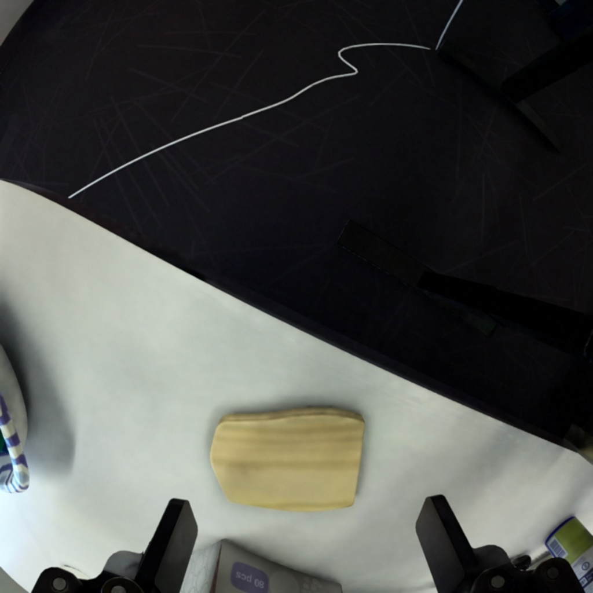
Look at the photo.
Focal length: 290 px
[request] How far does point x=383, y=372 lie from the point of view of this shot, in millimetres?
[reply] 120 millimetres.
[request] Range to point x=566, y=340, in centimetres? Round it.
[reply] 26 centimetres.
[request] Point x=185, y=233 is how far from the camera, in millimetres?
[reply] 835 millimetres.
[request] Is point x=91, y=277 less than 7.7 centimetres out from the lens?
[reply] No.
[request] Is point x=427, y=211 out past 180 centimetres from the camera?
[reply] No.
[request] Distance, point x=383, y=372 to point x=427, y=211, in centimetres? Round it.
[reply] 86 centimetres.
